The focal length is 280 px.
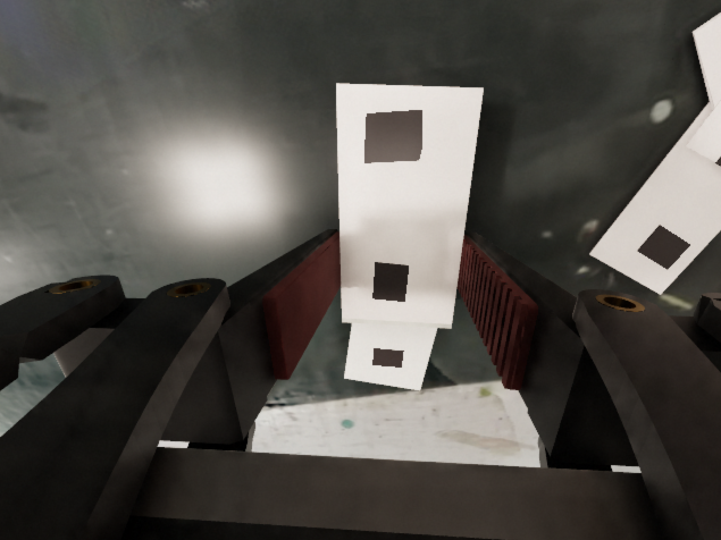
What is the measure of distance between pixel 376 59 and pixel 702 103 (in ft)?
0.470

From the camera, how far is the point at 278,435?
205 millimetres

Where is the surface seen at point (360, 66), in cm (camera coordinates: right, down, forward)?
(0.2, -8.7, 12.3)

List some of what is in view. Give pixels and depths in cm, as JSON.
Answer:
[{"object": "white card", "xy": [390, 145], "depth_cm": 9.8}]

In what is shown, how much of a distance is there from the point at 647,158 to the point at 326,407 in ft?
0.746

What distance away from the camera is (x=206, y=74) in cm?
13.4

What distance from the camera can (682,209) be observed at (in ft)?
0.381

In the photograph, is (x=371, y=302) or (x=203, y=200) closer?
(x=371, y=302)

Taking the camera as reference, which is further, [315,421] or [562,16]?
[315,421]

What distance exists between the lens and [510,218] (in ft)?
0.436

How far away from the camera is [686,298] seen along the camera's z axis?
132mm

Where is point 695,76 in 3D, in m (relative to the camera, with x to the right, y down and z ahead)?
(0.143, -0.082, 0.103)

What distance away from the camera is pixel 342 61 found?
12.3 centimetres

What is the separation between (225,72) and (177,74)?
0.022 m

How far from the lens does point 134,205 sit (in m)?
0.160

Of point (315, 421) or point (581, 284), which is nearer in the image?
point (581, 284)

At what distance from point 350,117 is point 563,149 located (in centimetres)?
10.0

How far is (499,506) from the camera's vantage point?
1.9 centimetres
